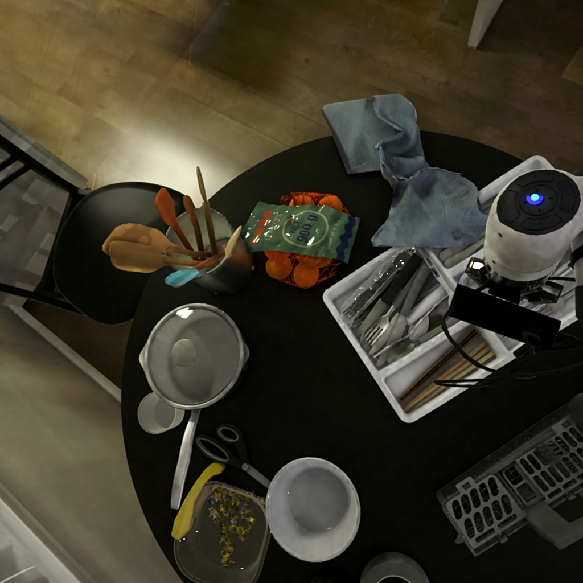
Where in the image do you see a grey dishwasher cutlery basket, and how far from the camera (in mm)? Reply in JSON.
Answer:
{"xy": [542, 513], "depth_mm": 606}

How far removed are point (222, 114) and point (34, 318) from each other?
119.7cm

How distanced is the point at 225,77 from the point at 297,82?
0.34m

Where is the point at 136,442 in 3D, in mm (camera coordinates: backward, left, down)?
(-914, 322, 314)

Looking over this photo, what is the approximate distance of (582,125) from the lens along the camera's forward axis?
1.62 m

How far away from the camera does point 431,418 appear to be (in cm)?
81.7

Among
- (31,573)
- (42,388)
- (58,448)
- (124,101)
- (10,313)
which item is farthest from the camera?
(124,101)

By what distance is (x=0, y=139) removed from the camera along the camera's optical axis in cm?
122.6

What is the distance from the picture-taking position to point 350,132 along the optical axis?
97.8cm

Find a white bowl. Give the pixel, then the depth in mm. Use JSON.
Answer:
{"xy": [309, 488], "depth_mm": 825}

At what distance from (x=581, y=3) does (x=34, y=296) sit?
229.6 centimetres

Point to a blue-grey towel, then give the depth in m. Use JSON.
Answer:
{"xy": [425, 209], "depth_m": 0.843}

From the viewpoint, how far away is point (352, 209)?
940mm

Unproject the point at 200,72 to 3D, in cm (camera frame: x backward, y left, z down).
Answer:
(-201.1, 41.5, -100.0)

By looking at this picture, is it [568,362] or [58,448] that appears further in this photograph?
[58,448]

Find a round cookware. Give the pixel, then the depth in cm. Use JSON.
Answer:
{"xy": [189, 344], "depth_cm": 80.3}

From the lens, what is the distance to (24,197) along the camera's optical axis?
1641 mm

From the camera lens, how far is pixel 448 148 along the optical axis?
0.93m

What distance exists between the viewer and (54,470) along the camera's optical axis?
1020 millimetres

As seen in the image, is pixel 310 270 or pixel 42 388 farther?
pixel 42 388

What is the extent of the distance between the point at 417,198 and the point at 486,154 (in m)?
0.21
